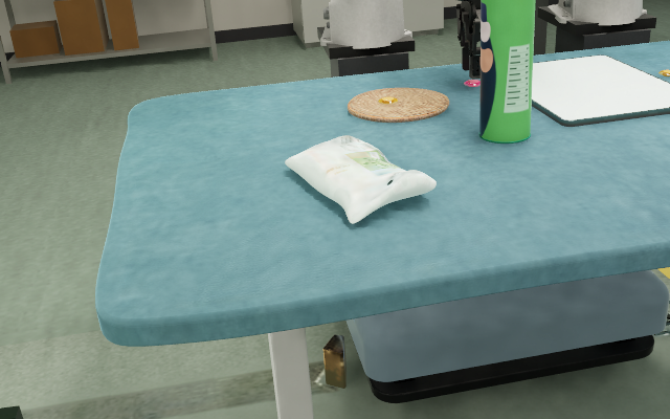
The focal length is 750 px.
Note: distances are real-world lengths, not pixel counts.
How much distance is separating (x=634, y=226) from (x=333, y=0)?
2.882ft

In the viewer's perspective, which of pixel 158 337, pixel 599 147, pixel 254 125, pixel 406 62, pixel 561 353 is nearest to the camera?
pixel 158 337

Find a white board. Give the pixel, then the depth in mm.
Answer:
(592, 78), 1211 mm

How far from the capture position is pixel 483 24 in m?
0.956

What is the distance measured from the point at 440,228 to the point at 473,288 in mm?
98

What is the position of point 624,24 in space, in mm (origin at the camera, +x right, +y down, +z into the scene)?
(585, -373, 1522)

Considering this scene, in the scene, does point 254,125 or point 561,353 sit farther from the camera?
point 561,353

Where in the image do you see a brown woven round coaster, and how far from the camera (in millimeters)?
(417, 98), 1173 millimeters

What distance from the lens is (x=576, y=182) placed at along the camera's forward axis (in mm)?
873

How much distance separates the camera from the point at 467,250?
0.744 m

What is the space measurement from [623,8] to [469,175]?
31.76 inches

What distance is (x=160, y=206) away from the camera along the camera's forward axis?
88.5 cm

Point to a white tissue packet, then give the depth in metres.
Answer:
[335, 175], 0.861 metres

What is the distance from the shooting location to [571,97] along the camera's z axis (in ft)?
3.695

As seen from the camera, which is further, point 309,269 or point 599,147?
point 599,147

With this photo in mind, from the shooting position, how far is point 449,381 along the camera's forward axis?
1589 mm

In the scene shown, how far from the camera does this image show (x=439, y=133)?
1.050m

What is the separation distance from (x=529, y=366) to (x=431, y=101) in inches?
28.87

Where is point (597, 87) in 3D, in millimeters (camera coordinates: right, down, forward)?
(405, -189, 1164)

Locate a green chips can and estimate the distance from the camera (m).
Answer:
[499, 78], 0.962 m

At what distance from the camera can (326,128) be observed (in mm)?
1099
